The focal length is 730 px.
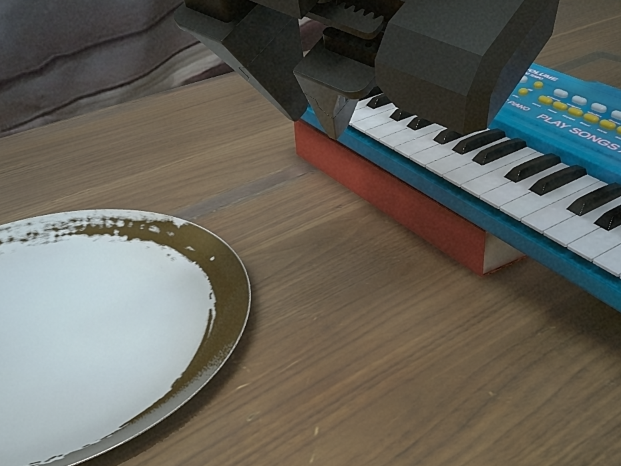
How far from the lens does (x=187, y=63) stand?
84.2cm

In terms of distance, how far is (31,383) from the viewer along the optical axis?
0.410 metres

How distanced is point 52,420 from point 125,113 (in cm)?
44.9

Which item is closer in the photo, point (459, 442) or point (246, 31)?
point (246, 31)

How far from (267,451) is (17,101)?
20.18 inches

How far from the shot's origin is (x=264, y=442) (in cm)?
36.5

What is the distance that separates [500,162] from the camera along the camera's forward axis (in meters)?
0.466

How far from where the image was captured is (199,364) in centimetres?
40.9

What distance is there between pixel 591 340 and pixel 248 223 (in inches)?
10.13

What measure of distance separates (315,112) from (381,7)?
0.066 m

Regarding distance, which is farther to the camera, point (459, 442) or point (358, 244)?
point (358, 244)

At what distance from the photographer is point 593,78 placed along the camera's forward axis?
30.35 inches

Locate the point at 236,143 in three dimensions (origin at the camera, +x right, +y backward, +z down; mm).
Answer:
(-69, -683, -84)

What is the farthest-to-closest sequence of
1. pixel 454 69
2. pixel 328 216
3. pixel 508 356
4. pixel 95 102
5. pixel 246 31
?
1. pixel 95 102
2. pixel 328 216
3. pixel 508 356
4. pixel 246 31
5. pixel 454 69

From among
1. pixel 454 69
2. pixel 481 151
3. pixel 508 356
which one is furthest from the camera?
pixel 481 151

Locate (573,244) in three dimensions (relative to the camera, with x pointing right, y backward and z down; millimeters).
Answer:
(139, -388, 6)

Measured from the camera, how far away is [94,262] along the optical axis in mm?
515

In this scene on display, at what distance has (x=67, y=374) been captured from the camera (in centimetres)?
41.4

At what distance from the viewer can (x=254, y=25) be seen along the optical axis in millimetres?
297

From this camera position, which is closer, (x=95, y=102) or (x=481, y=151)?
(x=481, y=151)

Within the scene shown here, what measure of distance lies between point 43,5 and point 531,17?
1.911ft

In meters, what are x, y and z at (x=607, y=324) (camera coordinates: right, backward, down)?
(0.173, -0.427, 0.053)

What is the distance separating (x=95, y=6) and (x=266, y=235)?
0.348 m
